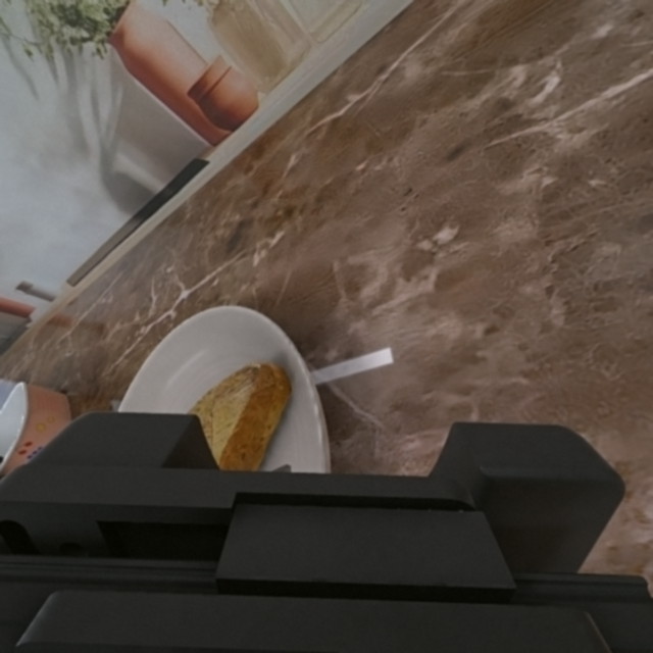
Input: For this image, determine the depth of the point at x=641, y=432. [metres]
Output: 0.130 m.
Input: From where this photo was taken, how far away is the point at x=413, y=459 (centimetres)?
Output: 17.6 cm.
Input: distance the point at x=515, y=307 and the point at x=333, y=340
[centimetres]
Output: 11.7 cm.
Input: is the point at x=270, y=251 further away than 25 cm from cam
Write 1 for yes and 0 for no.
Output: 1
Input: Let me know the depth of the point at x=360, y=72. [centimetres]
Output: 31.8 cm.
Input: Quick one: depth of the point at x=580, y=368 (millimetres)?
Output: 147 mm.
